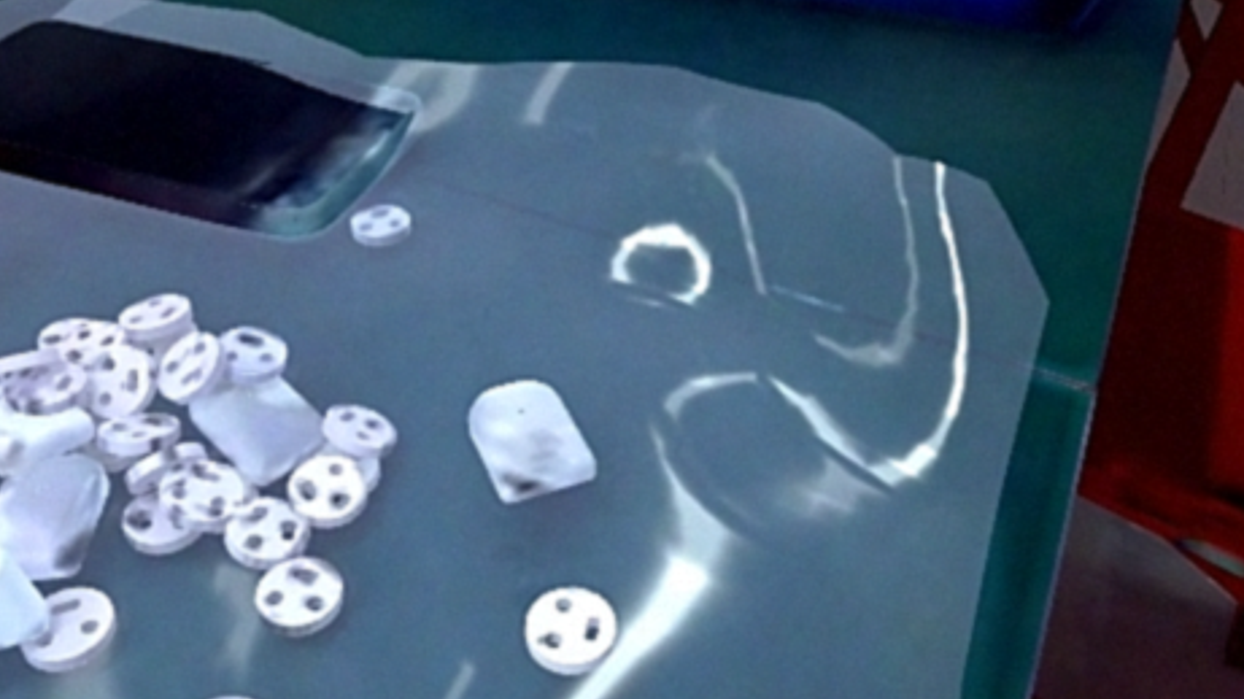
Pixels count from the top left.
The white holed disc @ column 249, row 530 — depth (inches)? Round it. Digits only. 10
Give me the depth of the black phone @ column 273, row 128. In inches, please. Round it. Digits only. 15
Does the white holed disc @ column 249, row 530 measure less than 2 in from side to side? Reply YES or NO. YES
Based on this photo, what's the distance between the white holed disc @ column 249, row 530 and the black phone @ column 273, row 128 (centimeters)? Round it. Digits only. 17
